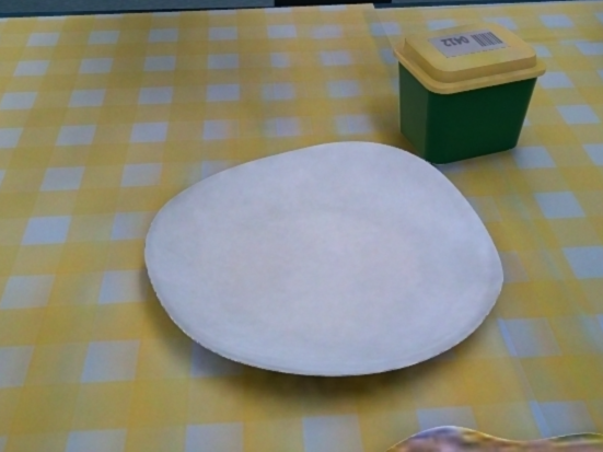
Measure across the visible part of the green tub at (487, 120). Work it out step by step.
Real size ≈ 8.6 cm
Edges: (399, 111), (522, 124)
Size in pixels = sqrt((522 - 399)^2 + (124 - 111)^2) = 124 px
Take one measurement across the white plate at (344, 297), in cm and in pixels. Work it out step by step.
Real size ≈ 19.4 cm
Edges: (162, 305), (483, 225)
Size in pixels = sqrt((483 - 162)^2 + (305 - 225)^2) = 331 px
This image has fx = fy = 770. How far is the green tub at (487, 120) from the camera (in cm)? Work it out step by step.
Depth = focal length * real size / size in pixels = 770 * 8.6 / 124 = 53.4 cm
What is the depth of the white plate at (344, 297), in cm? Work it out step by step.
Depth = focal length * real size / size in pixels = 770 * 19.4 / 331 = 45.1 cm
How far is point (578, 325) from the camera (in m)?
0.414
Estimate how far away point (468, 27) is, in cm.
54.2
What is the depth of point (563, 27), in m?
0.713
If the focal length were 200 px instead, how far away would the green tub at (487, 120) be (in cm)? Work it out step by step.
Depth = focal length * real size / size in pixels = 200 * 8.6 / 124 = 13.9 cm
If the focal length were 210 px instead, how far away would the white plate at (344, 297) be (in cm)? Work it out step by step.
Depth = focal length * real size / size in pixels = 210 * 19.4 / 331 = 12.3 cm
